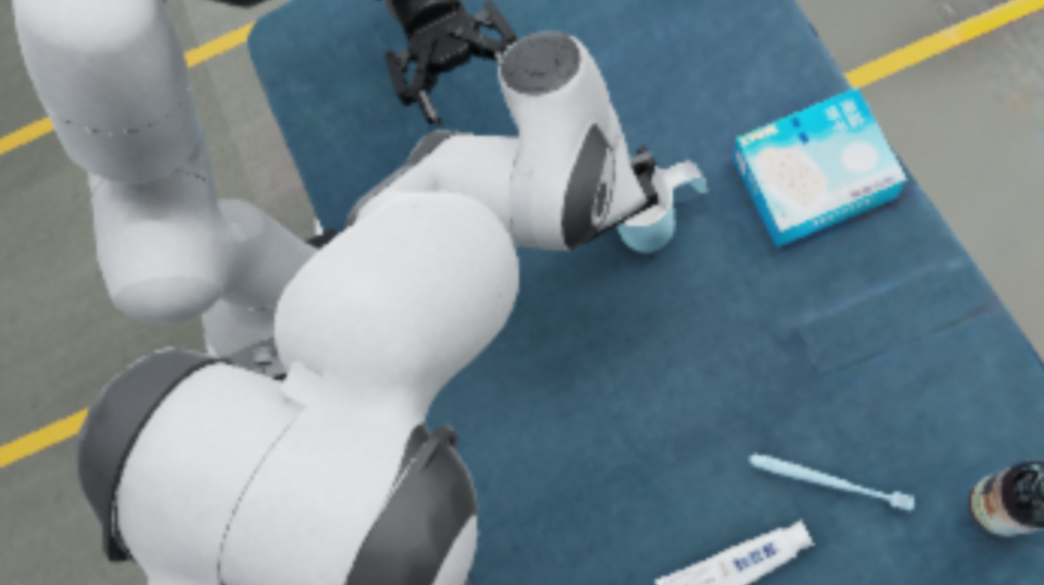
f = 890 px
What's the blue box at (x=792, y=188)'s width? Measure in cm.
17.2

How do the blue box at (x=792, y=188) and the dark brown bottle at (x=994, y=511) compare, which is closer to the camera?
dark brown bottle

